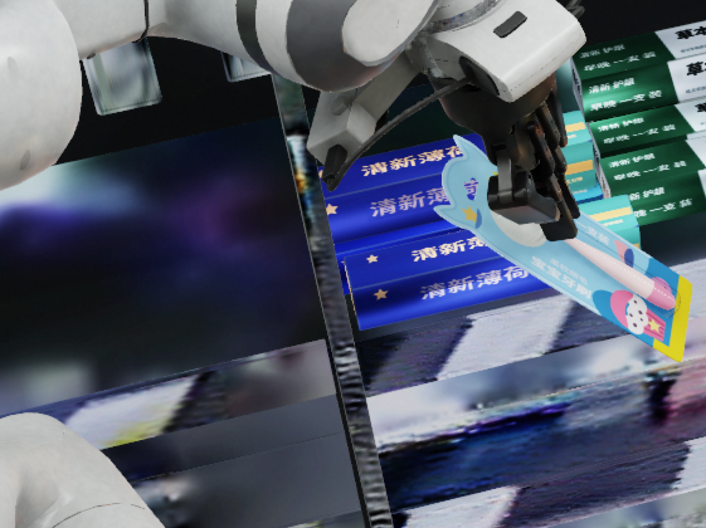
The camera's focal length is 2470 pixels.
Q: Depth of the spot at pixel (553,262) from the viewer (metres)? Number only.
A: 1.65
Q: Please compute the straight-line distance between the spot at pixel (634,93) and the spot at pixel (324,42). (in metres) Number only.
A: 0.65
Q: how far between the spot at pixel (628,77) and the spot at pixel (553,262)
(in metres) Number only.
A: 0.38
Q: What's the straight distance from the spot at pixel (617,143) over to the spot at pixel (546,27) (metres)? Number only.
A: 0.53
Q: How far is the spot at pixel (617,143) from me, looking through this camera (metres)? Number only.
A: 1.99
Q: How far is the spot at pixel (634,93) from where the picture was taken (metres)? Number only.
A: 2.00
Q: What's the depth of the spot at pixel (546,27) in this frame (metres)? Number only.
A: 1.47
Q: Of the spot at pixel (628,77) and the spot at pixel (324,42), is the latter farther from the camera? Yes or no?
A: no
